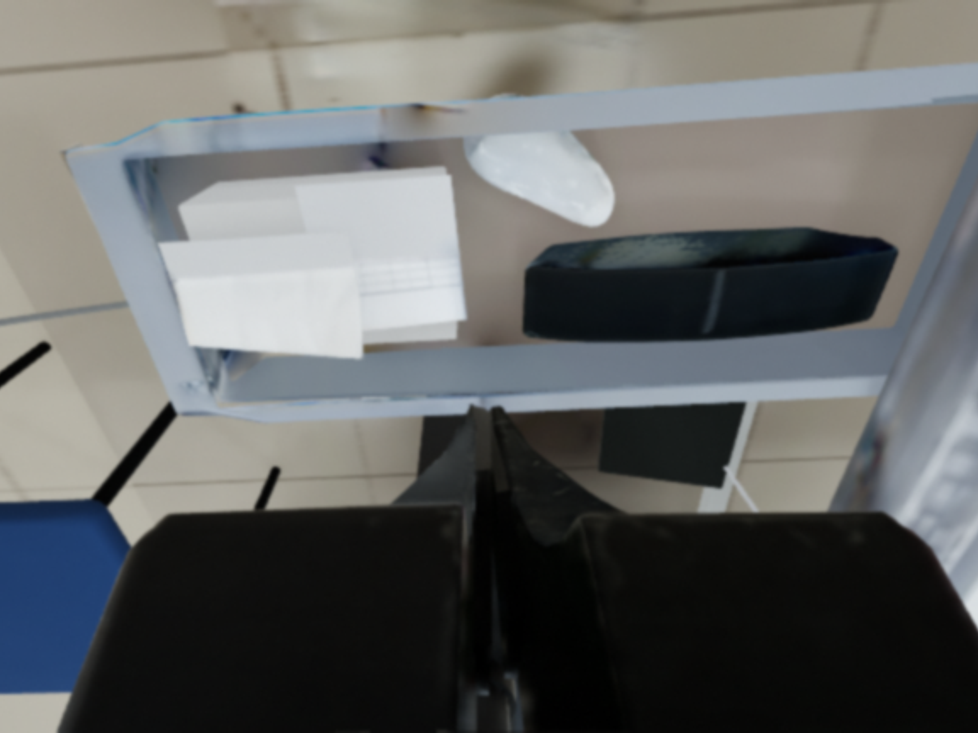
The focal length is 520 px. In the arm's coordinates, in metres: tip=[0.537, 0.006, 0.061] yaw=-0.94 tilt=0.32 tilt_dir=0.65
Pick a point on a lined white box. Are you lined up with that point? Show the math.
Lined white box: at (386, 223)
Going straight down, the gripper lands at: (476, 258)
Offset right in the image: about -0.032 m
Offset up in the image: about 0.029 m
Image right, in the arm's axes = (cos(yaw), sin(yaw)) = (cos(-0.94), sin(-0.94)) = (0.590, -0.808)
Image up, in the arm's axes = (-sin(yaw), cos(yaw)) = (0.808, 0.590)
Move = offset right * image right + offset up * image up = -0.032 * (0.590, -0.808) + 0.029 * (0.808, 0.590) = (0.005, 0.043) m
New position = tip + move = (0.537, 0.006) + (0.005, 0.043) = (0.542, 0.049) m
Distance to move = sqrt(0.005^2 + 0.043^2) = 0.043 m
Lined up (within 0.02 m)? 0.043 >= 0.02, so no
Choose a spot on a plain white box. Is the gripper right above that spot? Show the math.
Plain white box: at (260, 297)
Going straight down, the gripper lands at: (476, 258)
Offset right in the image: about -0.082 m
Offset up in the image: about 0.003 m
Image right, in the arm's axes = (cos(yaw), sin(yaw)) = (cos(-0.94), sin(-0.94)) = (0.590, -0.808)
Image up, in the arm's axes = (-sin(yaw), cos(yaw)) = (0.808, 0.590)
Move = offset right * image right + offset up * image up = -0.082 * (0.590, -0.808) + 0.003 * (0.808, 0.590) = (-0.046, 0.068) m
New position = tip + move = (0.537, 0.006) + (-0.046, 0.068) = (0.491, 0.074) m
Distance to move = sqrt((-0.046)^2 + 0.068^2) = 0.082 m
Lined up (within 0.02 m)? 0.082 >= 0.02, so no
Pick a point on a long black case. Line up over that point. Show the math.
Long black case: at (663, 290)
Going straight down, the gripper lands at: (476, 258)
Offset right in the image: about 0.077 m
Offset up in the image: about -0.008 m
Image right, in the arm's axes = (cos(yaw), sin(yaw)) = (cos(-0.94), sin(-0.94)) = (0.590, -0.808)
Image up, in the arm's axes = (-sin(yaw), cos(yaw)) = (0.808, 0.590)
Move = offset right * image right + offset up * image up = 0.077 * (0.590, -0.808) + (-0.008) * (0.808, 0.590) = (0.039, -0.067) m
New position = tip + move = (0.537, 0.006) + (0.039, -0.067) = (0.576, -0.061) m
Distance to move = sqrt(0.039^2 + (-0.067)^2) = 0.078 m
Already lined up (within 0.02 m)? 0.078 >= 0.02, so no
